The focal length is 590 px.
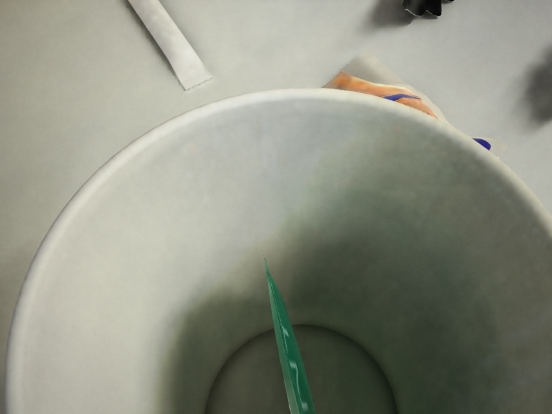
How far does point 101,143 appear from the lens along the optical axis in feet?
0.96

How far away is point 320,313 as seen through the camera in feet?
0.60

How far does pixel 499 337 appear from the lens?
112 mm

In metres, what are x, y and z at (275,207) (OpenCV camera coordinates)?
(0.000, 0.000, 0.136)

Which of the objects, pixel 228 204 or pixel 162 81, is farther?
pixel 162 81

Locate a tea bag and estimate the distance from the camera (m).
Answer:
[304,397], 0.128 m

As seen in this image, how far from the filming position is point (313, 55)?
0.32 meters

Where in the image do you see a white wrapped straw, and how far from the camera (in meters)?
[191, 74], 0.310 meters

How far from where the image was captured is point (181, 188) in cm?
11.7

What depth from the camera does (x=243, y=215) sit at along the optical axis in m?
0.14

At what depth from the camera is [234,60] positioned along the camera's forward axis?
0.32 m

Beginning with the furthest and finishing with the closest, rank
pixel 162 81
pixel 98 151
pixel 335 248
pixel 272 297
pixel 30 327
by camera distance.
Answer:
pixel 162 81 → pixel 98 151 → pixel 335 248 → pixel 272 297 → pixel 30 327

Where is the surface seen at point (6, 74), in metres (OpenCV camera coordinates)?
(-0.140, -0.069, 0.312)

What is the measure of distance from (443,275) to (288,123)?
0.159 feet

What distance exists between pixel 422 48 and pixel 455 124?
2.05 inches

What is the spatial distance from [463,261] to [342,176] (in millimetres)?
30

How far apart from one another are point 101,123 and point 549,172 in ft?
0.73

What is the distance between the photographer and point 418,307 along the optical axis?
14.5cm

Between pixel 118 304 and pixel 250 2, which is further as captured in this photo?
pixel 250 2
